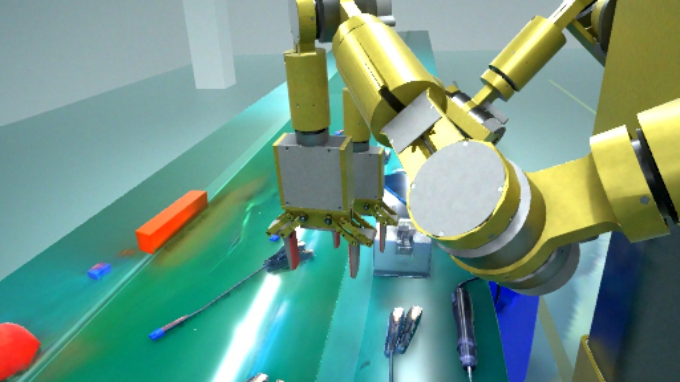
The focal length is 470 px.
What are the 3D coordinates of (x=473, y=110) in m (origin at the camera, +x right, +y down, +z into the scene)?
(0.267, -0.161, 0.938)

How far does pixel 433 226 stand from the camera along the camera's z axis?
30.9cm

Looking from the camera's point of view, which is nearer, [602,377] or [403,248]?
[602,377]

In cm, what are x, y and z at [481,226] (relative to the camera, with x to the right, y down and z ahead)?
(8.6, 2.1, 28.6)

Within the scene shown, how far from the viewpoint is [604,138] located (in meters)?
0.296

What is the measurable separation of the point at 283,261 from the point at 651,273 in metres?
0.729

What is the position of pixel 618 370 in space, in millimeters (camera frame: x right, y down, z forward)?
(413, 267, 696)

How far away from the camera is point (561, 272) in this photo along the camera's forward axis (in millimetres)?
363

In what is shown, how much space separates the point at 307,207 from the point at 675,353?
560 millimetres

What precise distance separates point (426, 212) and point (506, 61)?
2.322ft

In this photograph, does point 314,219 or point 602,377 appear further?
point 602,377

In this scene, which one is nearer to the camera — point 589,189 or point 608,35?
point 589,189

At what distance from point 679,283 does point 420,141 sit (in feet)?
1.618

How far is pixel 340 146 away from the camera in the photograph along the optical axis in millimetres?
558

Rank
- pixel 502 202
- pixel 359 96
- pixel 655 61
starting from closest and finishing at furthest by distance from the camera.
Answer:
pixel 502 202
pixel 359 96
pixel 655 61

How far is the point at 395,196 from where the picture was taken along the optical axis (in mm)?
1048

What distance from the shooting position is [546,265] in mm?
344

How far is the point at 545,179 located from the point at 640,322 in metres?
0.461

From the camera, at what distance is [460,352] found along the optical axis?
0.807 meters

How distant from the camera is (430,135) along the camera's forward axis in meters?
0.343

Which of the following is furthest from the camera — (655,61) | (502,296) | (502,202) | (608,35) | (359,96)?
(502,296)

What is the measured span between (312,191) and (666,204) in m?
0.391

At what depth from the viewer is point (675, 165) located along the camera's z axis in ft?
0.846
